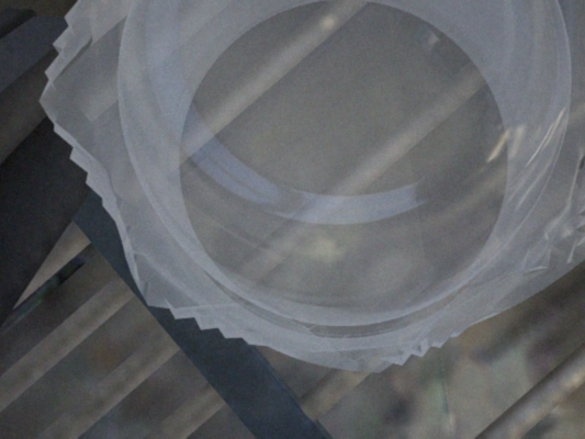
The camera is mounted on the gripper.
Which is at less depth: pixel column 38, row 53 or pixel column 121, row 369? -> Pixel column 38, row 53
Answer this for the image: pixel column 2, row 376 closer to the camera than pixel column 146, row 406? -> Yes
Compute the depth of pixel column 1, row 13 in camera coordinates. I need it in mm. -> 95 millimeters
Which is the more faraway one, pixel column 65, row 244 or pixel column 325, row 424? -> Pixel column 325, row 424
